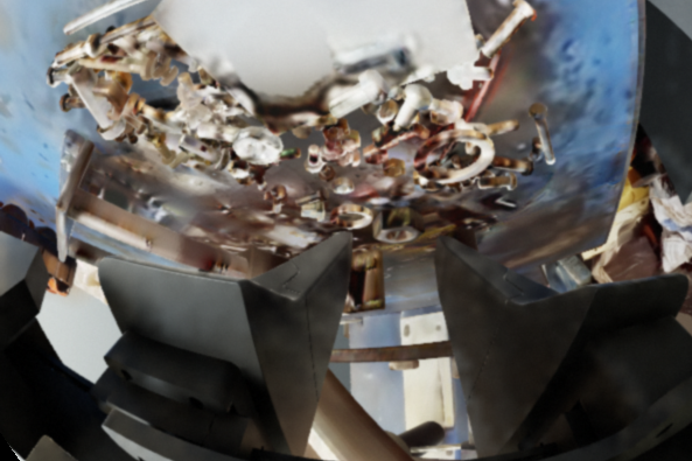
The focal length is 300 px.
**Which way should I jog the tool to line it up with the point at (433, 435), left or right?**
right

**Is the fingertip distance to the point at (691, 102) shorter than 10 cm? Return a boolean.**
False

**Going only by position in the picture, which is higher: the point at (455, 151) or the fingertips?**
The point at (455, 151)

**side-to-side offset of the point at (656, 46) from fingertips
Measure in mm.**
174 to the right

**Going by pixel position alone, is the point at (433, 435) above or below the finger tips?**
Below

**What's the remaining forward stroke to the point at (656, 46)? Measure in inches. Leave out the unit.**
2.0

